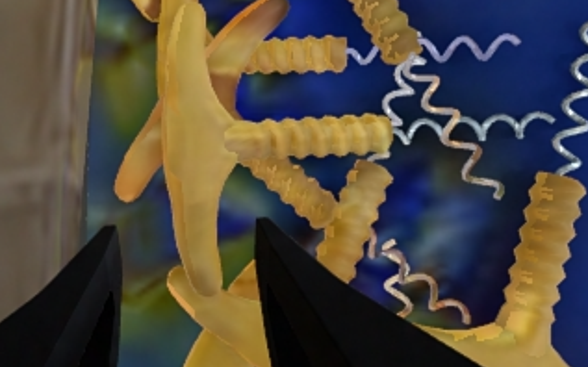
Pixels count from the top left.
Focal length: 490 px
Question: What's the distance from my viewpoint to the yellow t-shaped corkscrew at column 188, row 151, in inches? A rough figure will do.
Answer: Around 5 in.

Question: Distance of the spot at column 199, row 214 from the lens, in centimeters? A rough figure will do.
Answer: Close to 13 cm.

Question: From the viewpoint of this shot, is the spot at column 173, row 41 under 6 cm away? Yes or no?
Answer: No

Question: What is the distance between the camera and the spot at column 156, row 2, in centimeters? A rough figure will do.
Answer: Roughly 16 cm.

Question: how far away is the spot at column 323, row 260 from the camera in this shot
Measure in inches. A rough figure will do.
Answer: Somewhere near 6 in.

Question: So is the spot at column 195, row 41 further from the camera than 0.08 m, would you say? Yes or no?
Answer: Yes

